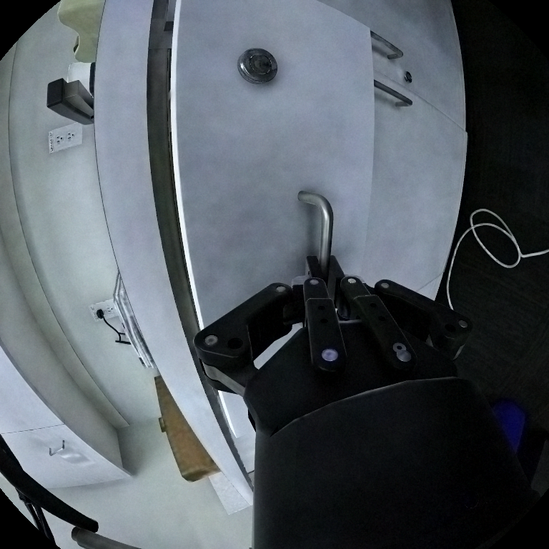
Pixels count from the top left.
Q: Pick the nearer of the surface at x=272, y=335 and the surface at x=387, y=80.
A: The surface at x=272, y=335.
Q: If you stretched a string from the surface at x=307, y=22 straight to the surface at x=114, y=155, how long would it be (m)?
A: About 0.160m, straight-line.
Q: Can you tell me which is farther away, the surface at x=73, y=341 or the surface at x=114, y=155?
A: It would be the surface at x=73, y=341.
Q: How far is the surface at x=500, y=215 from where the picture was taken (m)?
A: Around 0.466m.
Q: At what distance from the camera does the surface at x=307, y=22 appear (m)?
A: Somewhere near 0.097m.
